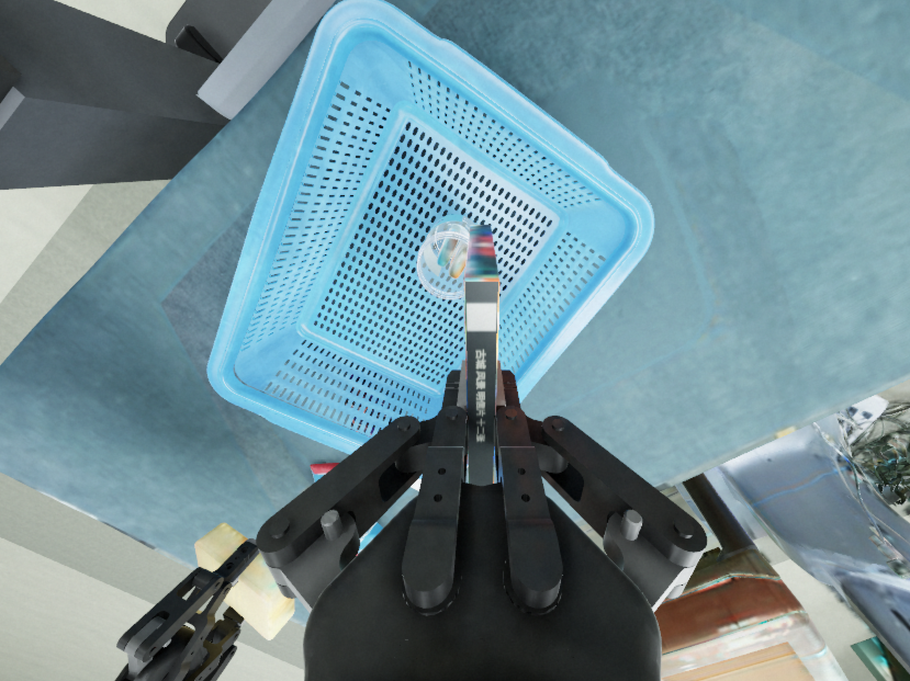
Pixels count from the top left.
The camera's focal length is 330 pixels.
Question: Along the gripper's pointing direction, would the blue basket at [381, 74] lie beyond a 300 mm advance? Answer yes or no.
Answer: No

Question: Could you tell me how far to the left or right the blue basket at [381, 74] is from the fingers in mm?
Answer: 74 to the left

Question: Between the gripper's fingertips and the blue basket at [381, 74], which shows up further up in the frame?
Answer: The blue basket at [381, 74]

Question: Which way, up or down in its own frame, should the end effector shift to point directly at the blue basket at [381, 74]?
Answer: up

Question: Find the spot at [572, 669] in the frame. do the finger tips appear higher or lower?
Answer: Higher

